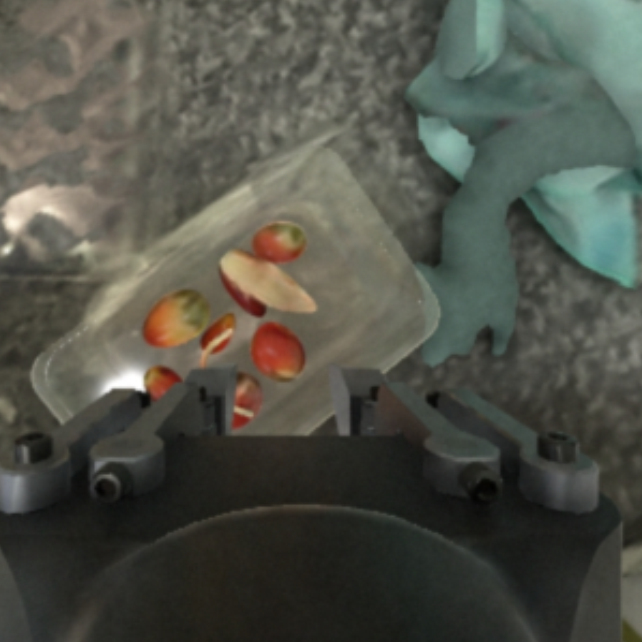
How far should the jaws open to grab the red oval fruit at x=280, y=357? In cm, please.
2.2 centimetres
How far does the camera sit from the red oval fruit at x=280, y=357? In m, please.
0.208 metres
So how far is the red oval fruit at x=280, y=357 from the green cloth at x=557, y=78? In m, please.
0.163 metres
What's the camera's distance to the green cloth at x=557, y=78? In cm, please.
20.8 centimetres
